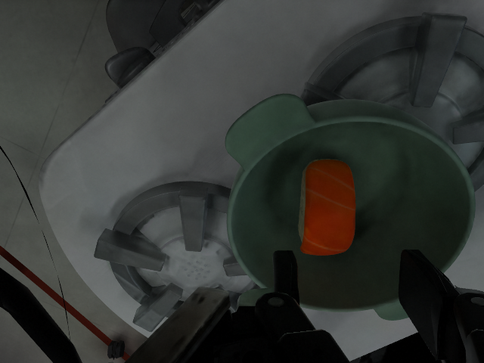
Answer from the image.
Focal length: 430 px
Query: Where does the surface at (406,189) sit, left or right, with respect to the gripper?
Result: right
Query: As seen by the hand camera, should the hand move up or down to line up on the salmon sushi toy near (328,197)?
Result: up
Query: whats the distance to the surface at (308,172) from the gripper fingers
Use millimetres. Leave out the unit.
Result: 71
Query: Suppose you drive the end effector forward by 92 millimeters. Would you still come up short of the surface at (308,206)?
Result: No
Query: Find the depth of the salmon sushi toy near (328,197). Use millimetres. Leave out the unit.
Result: 224
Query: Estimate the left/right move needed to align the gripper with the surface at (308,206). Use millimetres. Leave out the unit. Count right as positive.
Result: -8
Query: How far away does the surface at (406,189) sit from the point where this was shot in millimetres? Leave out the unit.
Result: 251
